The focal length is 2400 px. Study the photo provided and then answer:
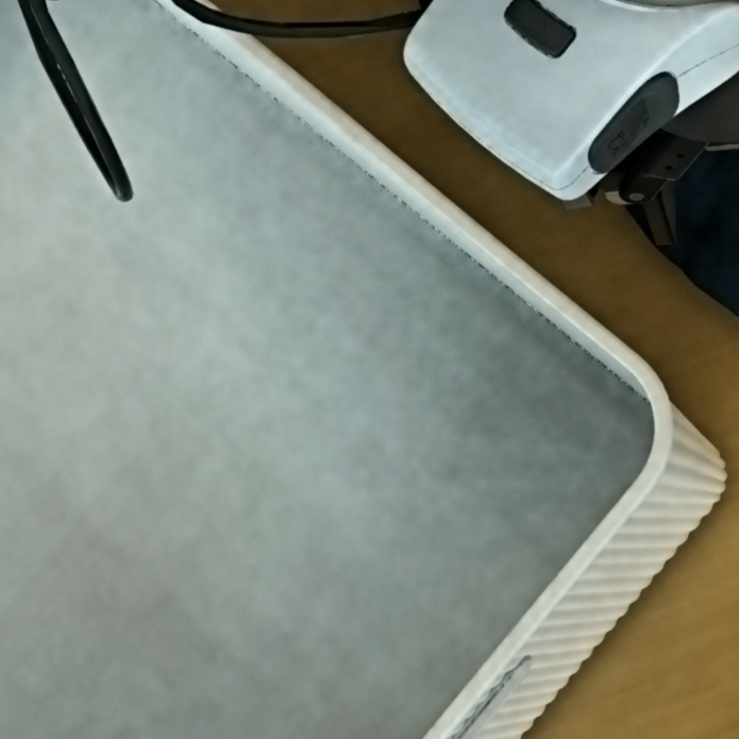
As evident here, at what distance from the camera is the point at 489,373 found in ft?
2.829

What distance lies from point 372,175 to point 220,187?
2.62 inches

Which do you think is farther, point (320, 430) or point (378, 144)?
point (320, 430)

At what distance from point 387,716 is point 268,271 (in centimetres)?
17.1

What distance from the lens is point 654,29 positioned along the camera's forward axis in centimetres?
61.5

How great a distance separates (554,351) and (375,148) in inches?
6.36

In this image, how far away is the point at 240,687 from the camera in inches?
34.40

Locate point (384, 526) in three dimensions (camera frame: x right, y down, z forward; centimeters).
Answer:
(0.5, 5.7, 86.6)

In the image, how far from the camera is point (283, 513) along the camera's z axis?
34.59 inches

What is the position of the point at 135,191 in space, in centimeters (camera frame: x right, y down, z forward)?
(-8.9, -6.8, 91.5)

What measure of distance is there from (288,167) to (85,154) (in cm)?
8.4

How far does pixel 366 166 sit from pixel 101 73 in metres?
0.150

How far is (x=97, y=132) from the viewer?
0.685m

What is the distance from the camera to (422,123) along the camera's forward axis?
88.8 cm

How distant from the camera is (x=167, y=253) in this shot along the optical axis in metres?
0.908

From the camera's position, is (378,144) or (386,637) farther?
(386,637)

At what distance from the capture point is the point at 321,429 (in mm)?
879

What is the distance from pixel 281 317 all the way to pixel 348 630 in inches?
4.68

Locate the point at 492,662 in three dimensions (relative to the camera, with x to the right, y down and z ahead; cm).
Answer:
(3.5, 8.4, 68.7)

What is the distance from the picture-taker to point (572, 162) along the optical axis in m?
0.621
